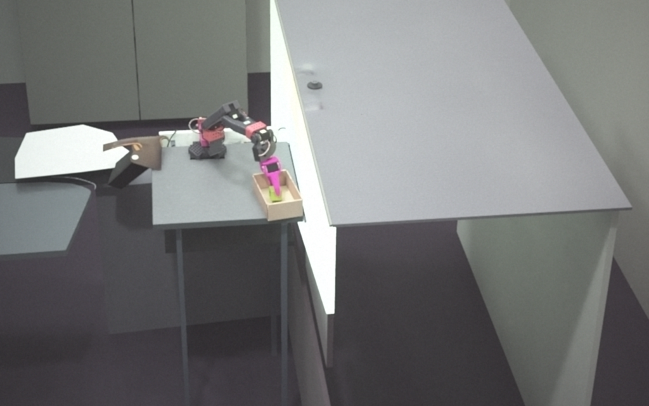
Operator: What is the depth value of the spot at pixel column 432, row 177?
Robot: Approximately 10.6 ft
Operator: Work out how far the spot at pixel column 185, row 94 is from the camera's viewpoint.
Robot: Approximately 17.9 ft
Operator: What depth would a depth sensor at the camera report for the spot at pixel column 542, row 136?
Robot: Approximately 11.2 ft
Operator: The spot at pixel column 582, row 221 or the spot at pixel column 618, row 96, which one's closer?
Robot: The spot at pixel column 582, row 221
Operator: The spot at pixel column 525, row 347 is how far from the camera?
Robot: Approximately 13.1 ft
